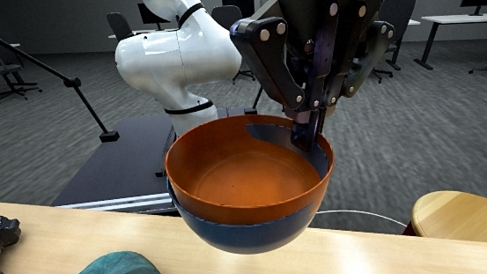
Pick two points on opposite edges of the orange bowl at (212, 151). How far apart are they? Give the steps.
Physical size: about 12.0 cm
Edges: (170, 182), (333, 155)
Size in pixels = sqrt((333 - 170)^2 + (182 - 155)^2) = 165 px
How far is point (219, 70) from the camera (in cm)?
47.9
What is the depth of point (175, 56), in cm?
44.1
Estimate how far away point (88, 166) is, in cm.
80.2
